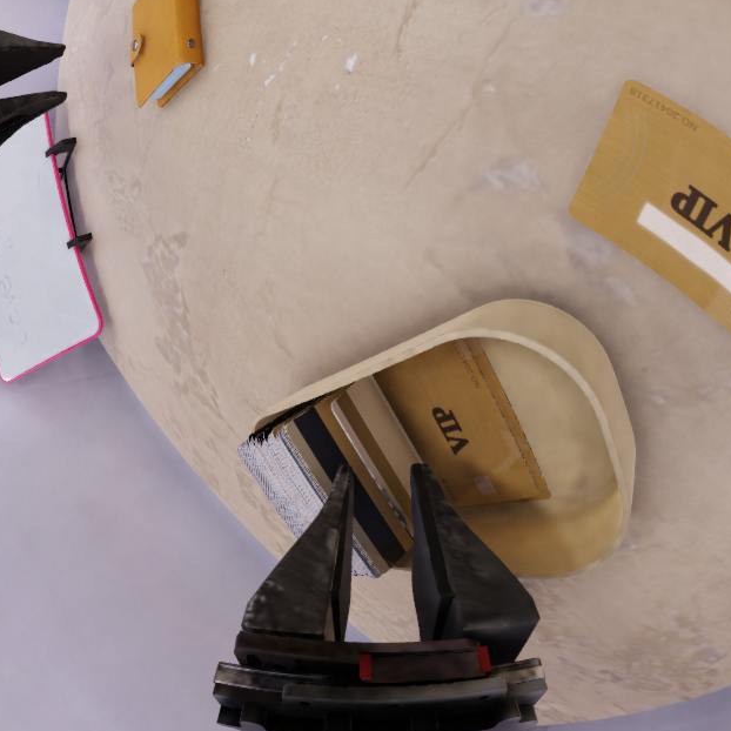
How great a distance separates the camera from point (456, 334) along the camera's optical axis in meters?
0.10

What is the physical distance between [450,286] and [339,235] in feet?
0.20

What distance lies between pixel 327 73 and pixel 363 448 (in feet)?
0.54

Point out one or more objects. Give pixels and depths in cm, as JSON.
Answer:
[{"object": "beige oval container", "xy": [583, 455], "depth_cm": 13.5}, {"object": "gold credit card", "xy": [475, 346], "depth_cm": 14.7}, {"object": "card holder", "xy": [156, 72], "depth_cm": 17.5}]

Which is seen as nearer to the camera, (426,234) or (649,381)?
(649,381)

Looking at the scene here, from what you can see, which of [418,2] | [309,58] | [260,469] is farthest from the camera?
[260,469]

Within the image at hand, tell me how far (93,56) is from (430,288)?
51.0 centimetres

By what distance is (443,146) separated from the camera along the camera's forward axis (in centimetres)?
12.5

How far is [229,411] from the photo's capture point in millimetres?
318

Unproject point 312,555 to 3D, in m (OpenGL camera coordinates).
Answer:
(-0.016, -0.055, -0.101)

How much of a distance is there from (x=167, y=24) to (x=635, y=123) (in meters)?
0.27

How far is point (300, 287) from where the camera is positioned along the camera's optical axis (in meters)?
0.20

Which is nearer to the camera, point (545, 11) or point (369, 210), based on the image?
point (545, 11)

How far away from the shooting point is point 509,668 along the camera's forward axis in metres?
0.07

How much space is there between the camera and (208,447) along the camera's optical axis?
39.2cm

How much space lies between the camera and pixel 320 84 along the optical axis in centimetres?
14.1

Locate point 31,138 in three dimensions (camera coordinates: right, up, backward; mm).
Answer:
(-508, 343, -345)

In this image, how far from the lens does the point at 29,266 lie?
0.41 meters
